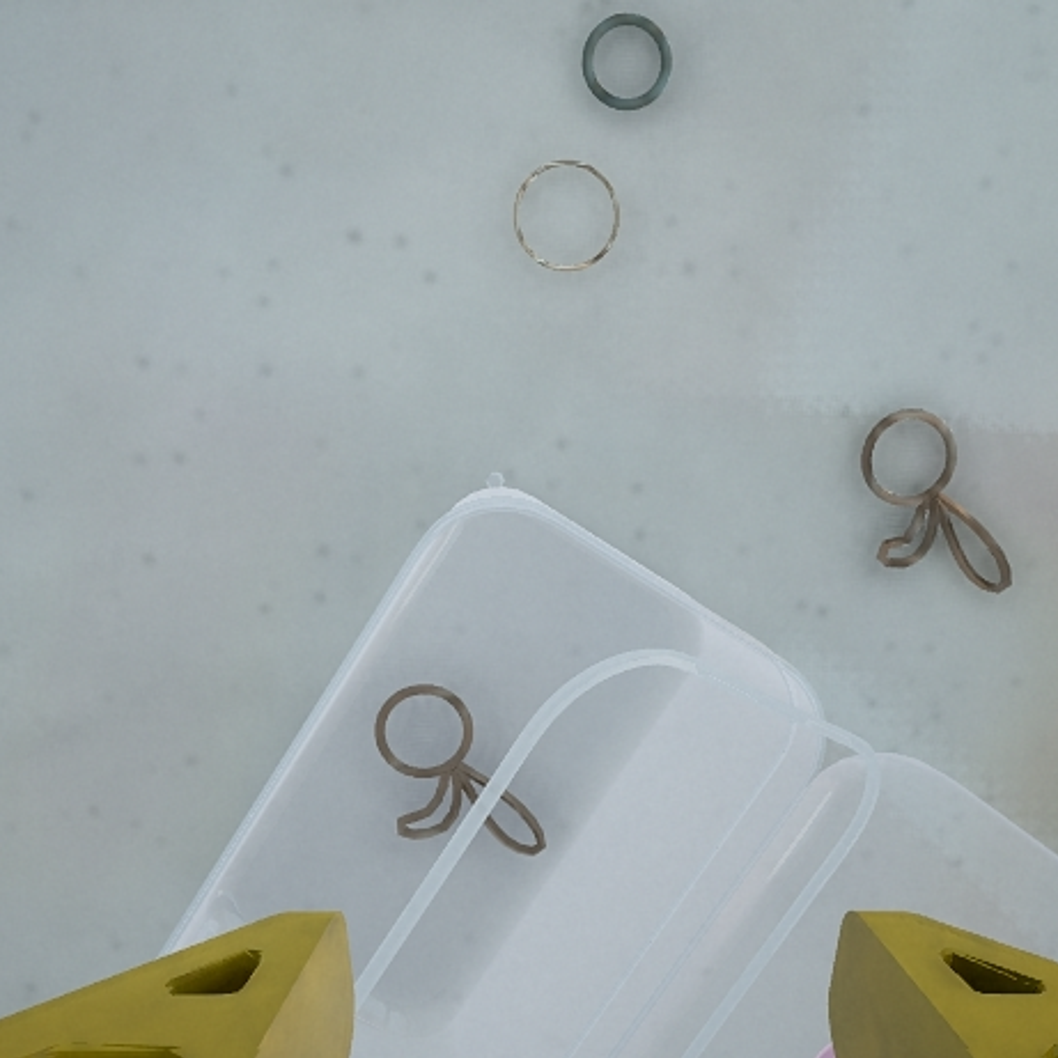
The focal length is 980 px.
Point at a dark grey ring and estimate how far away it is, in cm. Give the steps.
Position in the image: (613, 24)
Edge pixels: (594, 95), (660, 28)
Apparent span = √((660 - 594)² + (95 - 28)²) = 94 px
Physical span ≈ 1.7 cm
Distance from the camera = focal length × physical span / apparent span = 980 × 1.7 / 94 = 17.7 cm
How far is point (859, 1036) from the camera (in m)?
0.080
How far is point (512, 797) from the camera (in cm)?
20.2
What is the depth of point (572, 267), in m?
0.189
